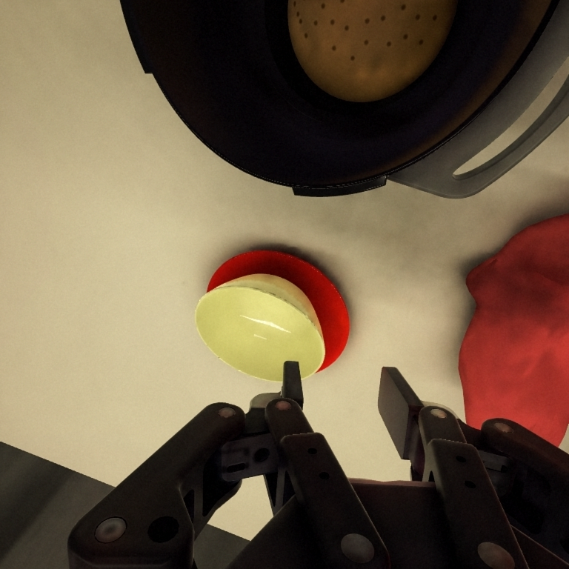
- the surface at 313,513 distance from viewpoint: 7.5 cm
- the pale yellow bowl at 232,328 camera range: 24.8 cm
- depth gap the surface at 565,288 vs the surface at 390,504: 7.2 cm
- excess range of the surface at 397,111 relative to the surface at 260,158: 4.1 cm
